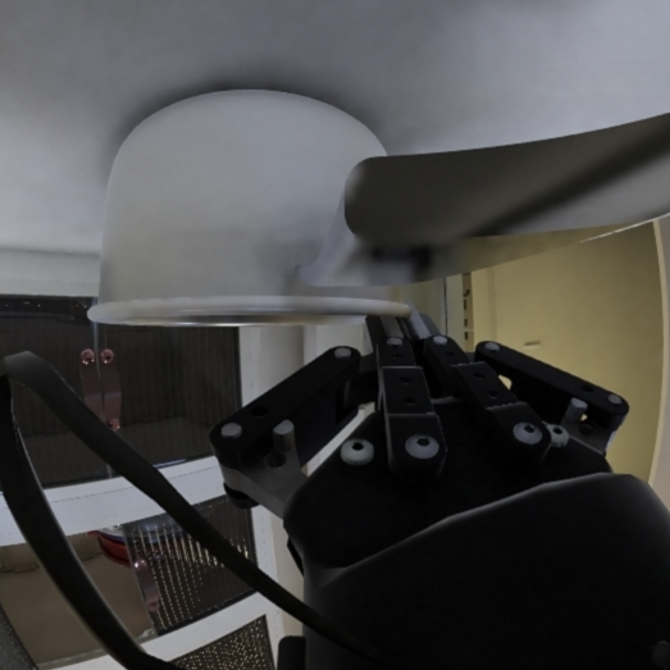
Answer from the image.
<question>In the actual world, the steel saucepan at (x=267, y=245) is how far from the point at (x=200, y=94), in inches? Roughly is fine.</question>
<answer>Approximately 3 inches</answer>
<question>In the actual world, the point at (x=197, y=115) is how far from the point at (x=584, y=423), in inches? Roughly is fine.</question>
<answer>Approximately 6 inches</answer>
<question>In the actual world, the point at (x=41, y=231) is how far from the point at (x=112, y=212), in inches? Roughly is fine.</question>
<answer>Approximately 8 inches</answer>
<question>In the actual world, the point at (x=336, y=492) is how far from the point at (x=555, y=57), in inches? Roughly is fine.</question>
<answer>Approximately 6 inches</answer>
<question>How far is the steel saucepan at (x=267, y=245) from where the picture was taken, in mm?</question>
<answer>Approximately 98 millimetres</answer>
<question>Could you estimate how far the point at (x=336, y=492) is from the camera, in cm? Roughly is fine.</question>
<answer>Approximately 7 centimetres</answer>
